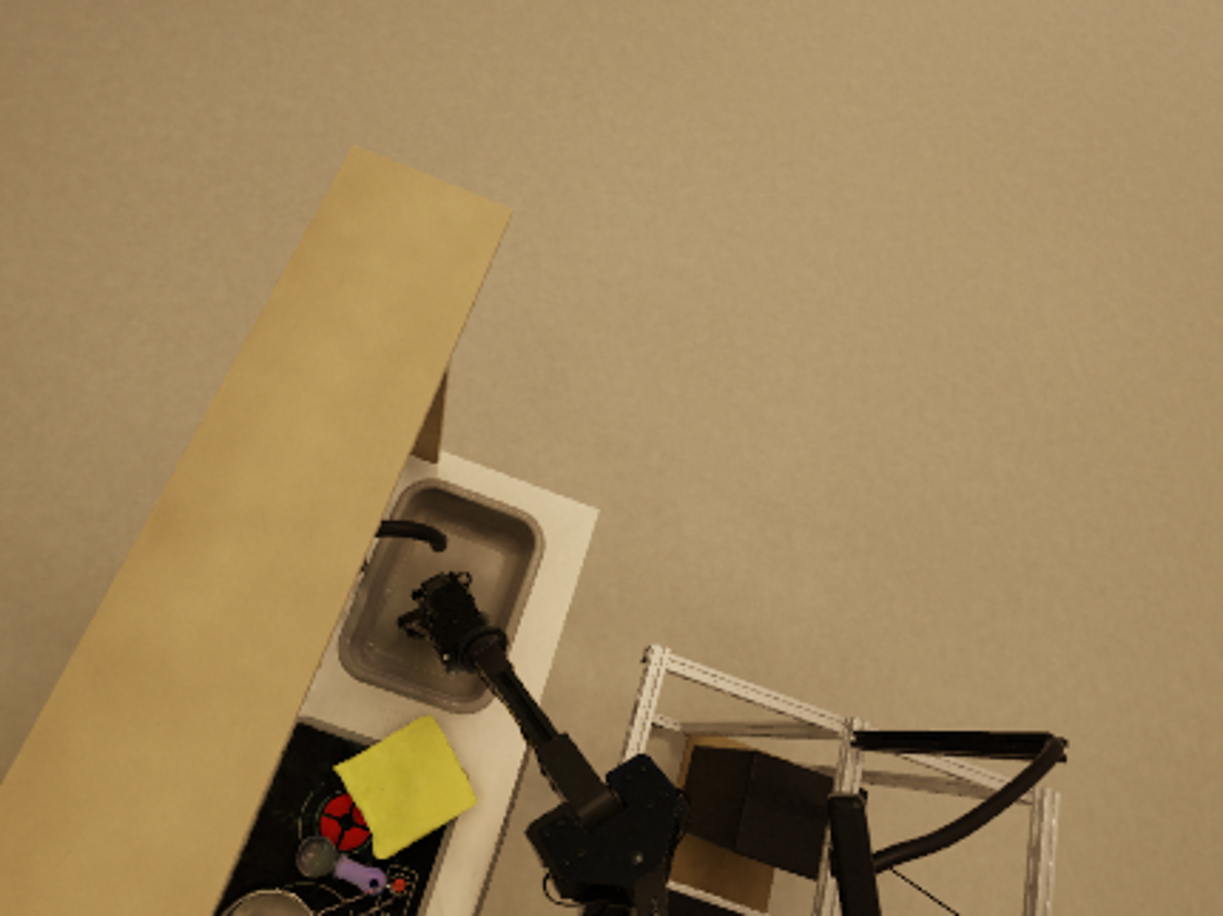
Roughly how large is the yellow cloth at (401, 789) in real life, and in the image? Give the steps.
True size ≈ 10.7 cm
Endpoints: (361, 812), (457, 757)
Apparent size = sqrt((457 - 361)^2 + (812 - 757)^2) = 111 px
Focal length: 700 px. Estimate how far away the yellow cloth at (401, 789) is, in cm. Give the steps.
Distance from the camera = focal length * true size / apparent size = 700 * 10.7 / 111 = 67.5 cm
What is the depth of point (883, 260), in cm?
193.6
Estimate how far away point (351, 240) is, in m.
0.409
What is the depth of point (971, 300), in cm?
194.6
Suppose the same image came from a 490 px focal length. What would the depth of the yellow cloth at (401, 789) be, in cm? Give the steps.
Distance from the camera = focal length * true size / apparent size = 490 * 10.7 / 111 = 47.2 cm
